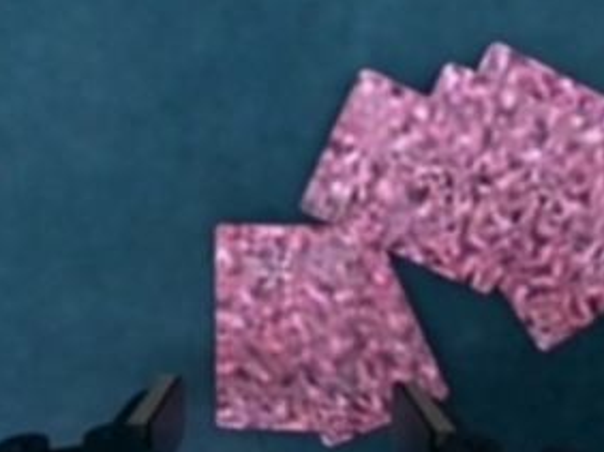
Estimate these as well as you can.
**For the playing card at (279, 333), is its width over 0.09m?**
Nope

**Find the distance between the playing card at (279, 333) and the camera. Give it in meters. Roughly is fine.**
0.19

**how big is the playing card at (279, 333) lengthwise
Give it in meters. Roughly is fine.**
0.09

